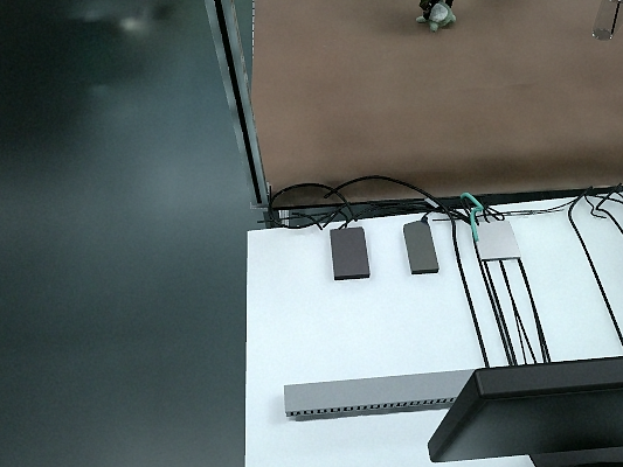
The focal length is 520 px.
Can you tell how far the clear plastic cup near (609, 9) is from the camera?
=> 1.46 m
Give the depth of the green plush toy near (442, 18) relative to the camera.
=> 1.56 m
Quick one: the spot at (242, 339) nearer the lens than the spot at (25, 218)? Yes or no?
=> yes
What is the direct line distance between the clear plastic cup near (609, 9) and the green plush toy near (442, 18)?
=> 0.46 m
